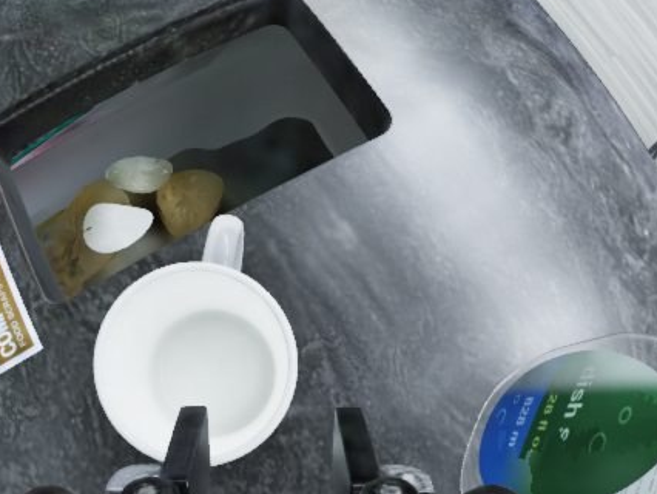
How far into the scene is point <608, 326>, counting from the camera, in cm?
30.8
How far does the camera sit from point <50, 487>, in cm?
8.6
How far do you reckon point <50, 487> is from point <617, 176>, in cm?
38.0
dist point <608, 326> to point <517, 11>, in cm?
24.4
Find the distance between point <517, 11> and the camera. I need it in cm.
37.3
